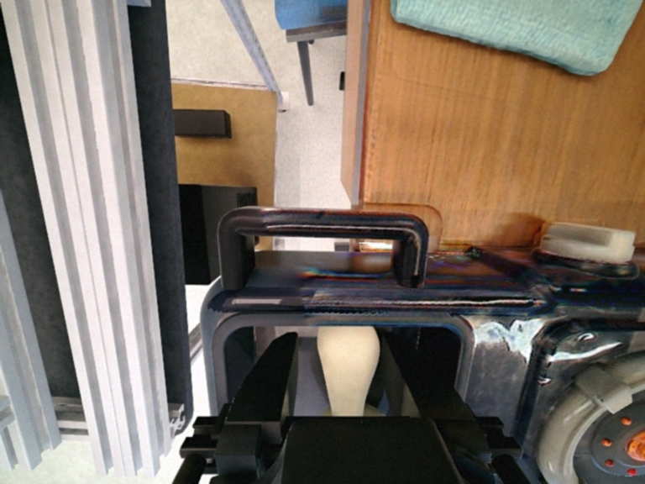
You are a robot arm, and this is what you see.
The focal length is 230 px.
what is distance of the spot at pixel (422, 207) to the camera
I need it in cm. around 12.0 cm
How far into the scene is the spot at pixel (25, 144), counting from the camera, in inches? around 5.8 in
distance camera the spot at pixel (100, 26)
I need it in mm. around 101 mm
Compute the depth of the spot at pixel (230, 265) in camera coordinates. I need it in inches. around 3.2 in
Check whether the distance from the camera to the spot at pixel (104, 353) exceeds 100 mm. yes
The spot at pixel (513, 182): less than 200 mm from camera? yes
